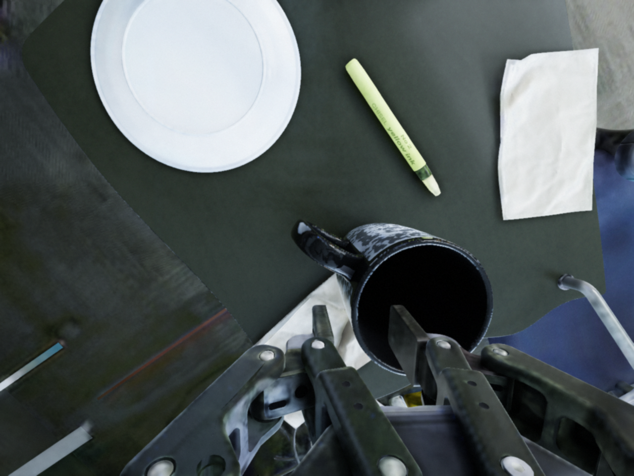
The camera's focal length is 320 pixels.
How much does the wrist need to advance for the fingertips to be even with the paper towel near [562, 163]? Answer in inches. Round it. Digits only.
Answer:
7
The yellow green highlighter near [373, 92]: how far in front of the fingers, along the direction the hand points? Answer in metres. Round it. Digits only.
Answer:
0.17
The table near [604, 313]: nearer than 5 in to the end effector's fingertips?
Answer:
no
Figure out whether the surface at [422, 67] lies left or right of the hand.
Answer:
right
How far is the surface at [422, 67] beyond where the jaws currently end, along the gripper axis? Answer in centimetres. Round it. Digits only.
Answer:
18
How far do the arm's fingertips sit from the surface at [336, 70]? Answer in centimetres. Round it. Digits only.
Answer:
25
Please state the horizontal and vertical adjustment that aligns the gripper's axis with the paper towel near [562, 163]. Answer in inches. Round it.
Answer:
10 right, then 3 up
